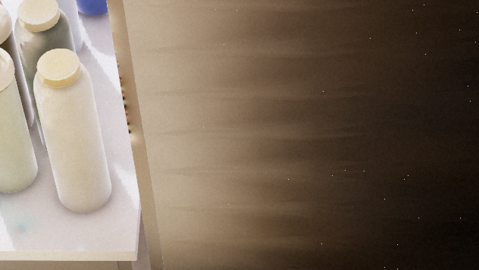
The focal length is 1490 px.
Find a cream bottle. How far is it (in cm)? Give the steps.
Position in the image: (72, 104)
Endpoints: (46, 144), (101, 133)
Span in the image = sqrt((101 - 46)**2 + (144 - 133)**2) = 56 px
Physical span ~ 4.7 cm
Depth = focal length * physical span / span in the image = 1490 * 4.7 / 56 = 125.1 cm
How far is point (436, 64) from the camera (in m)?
1.097
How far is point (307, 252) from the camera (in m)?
1.289
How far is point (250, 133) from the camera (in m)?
1.168
